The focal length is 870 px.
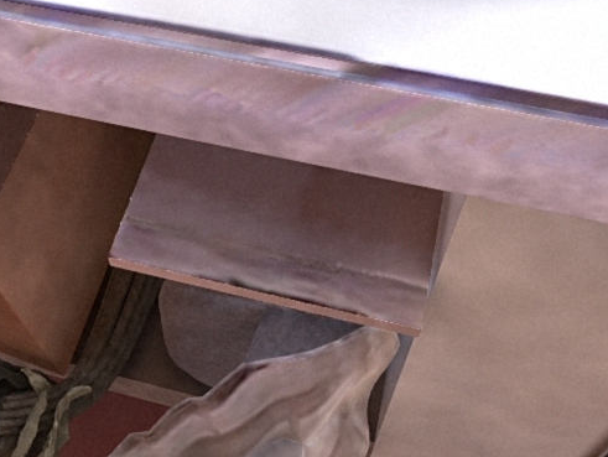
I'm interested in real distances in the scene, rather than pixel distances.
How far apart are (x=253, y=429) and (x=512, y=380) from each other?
14.0cm

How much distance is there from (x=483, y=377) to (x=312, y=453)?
112 millimetres

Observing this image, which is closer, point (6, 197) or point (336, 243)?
point (336, 243)

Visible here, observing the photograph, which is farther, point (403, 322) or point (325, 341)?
point (325, 341)

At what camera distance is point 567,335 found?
40.2 cm

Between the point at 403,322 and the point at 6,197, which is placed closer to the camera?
the point at 403,322

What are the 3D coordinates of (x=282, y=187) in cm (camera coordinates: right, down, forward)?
(-1.0, -1.9, 40.8)

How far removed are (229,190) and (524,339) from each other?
152 millimetres

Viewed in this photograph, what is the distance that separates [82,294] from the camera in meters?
0.595

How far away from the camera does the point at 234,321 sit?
1.612 ft

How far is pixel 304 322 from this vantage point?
0.445 meters

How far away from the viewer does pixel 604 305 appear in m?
0.374

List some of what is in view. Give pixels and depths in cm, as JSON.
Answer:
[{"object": "dirty sack", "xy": [281, 413], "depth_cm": 48.1}]

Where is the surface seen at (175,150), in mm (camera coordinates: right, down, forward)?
(-63, -38, 416)

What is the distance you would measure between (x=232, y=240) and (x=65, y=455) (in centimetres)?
67.3

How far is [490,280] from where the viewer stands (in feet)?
1.238

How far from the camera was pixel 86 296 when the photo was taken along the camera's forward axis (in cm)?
60.5

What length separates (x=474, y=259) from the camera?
0.366m
